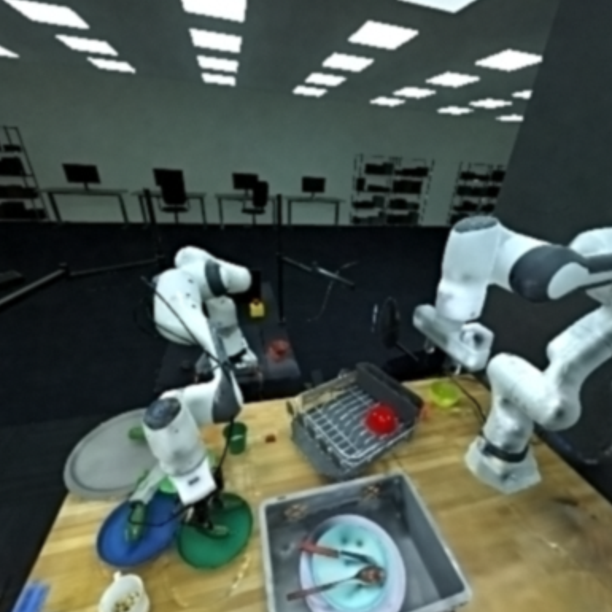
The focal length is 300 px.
For this image, is the dark green plate at (224,552) less than 49 centimetres away from the camera? Reply YES or NO. Answer: NO
Taking depth into account, what's the distance between the dark green plate at (224,552) and the gray storage bin at (434,581) in centimeters? Answer: 49.8 centimetres
Find the distance between the gray storage bin at (434,581) and the camera. I need it in centimeters. Answer: 62.1 centimetres
Distance of the light blue plate at (355,595) from the lens in centimeters? Answer: 60.6 centimetres
